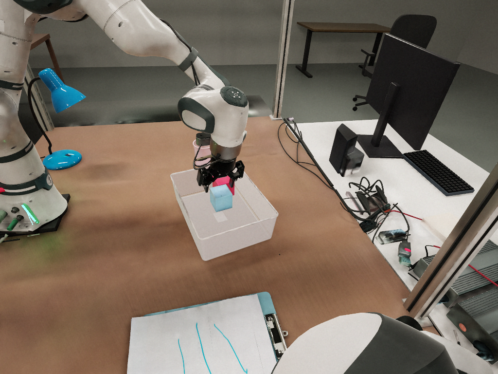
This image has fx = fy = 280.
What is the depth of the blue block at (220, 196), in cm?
96.8
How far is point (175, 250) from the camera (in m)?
0.82
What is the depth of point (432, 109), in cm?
100.1
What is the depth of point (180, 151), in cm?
126.8
